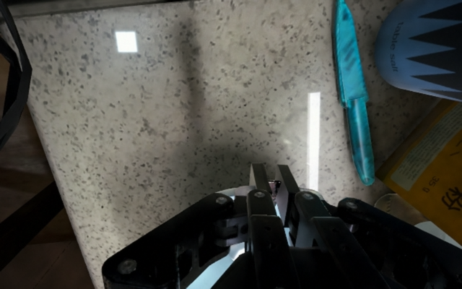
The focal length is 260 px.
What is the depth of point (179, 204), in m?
0.29
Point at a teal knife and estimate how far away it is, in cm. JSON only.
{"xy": [360, 118], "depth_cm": 24.8}
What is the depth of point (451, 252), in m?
0.09
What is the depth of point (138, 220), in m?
0.30
